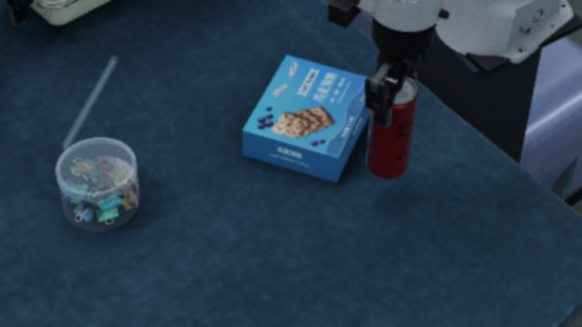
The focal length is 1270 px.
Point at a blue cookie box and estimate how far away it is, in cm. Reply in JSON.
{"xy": [316, 110], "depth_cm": 173.8}
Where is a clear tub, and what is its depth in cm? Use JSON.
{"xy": [76, 214], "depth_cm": 159.2}
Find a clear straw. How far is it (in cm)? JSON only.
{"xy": [72, 135], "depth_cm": 171.5}
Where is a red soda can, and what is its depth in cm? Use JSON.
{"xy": [390, 142], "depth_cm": 159.6}
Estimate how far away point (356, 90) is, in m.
1.77
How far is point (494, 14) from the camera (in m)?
1.88
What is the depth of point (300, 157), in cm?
169.8
